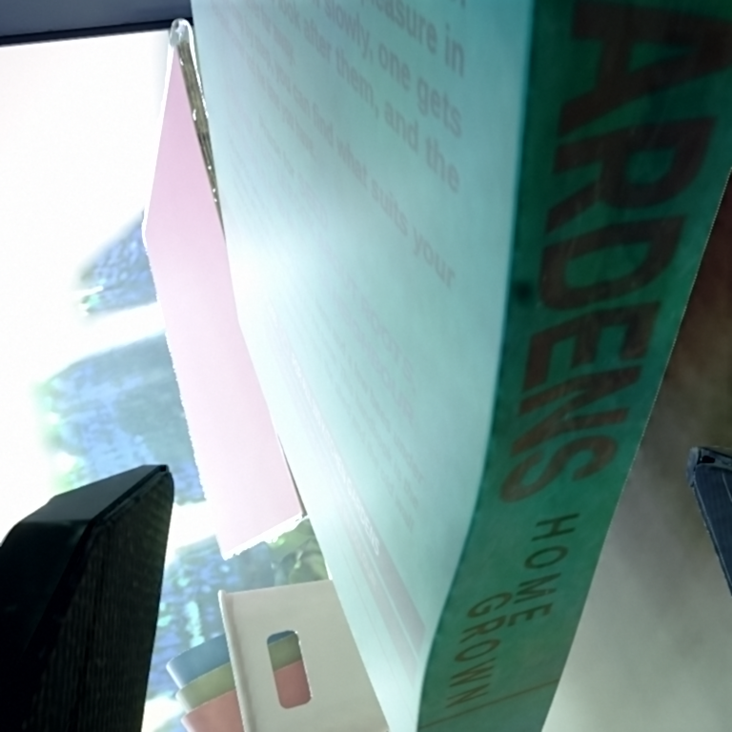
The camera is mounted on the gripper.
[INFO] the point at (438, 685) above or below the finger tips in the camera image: below
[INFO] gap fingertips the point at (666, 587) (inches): 3.4
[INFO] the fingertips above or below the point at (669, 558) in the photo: above
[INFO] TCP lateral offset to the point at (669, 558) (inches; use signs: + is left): -2.0
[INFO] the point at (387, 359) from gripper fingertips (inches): 1.1
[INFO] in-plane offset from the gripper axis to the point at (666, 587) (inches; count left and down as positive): (-2.1, 2.3)
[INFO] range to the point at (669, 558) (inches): 6.3
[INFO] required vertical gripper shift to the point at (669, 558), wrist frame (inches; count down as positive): 2.0
